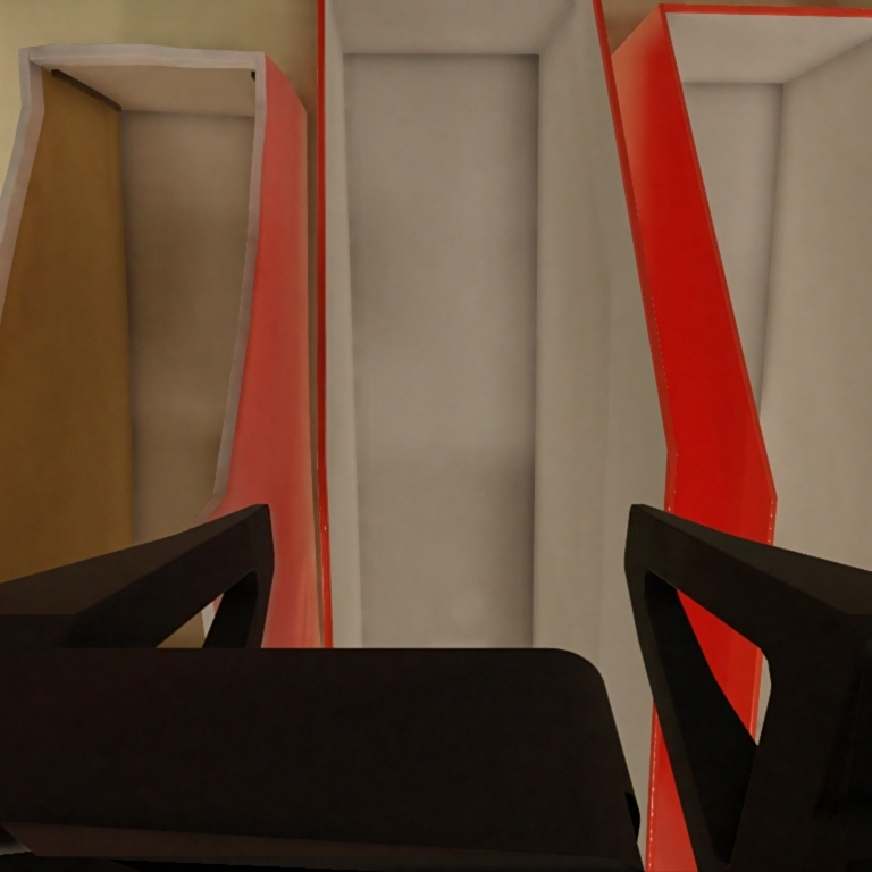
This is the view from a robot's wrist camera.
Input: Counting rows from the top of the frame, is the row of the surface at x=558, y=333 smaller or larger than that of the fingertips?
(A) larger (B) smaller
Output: B
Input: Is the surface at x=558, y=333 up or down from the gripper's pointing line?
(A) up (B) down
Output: B
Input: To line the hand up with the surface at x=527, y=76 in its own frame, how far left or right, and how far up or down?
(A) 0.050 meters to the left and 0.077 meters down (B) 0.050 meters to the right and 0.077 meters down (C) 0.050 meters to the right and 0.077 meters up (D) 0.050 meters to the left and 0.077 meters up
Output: C
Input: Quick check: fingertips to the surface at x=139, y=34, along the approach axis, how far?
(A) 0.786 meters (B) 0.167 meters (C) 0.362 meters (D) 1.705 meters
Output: C
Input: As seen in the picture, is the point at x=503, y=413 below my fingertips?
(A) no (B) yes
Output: A
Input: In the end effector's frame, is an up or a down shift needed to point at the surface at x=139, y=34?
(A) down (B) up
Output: B
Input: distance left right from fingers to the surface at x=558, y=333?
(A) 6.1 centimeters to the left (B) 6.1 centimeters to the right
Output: B
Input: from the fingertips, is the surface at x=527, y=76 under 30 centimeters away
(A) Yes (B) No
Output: B
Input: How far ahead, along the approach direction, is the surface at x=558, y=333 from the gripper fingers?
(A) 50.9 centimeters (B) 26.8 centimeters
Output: B
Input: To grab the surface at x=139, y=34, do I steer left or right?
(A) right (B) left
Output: B
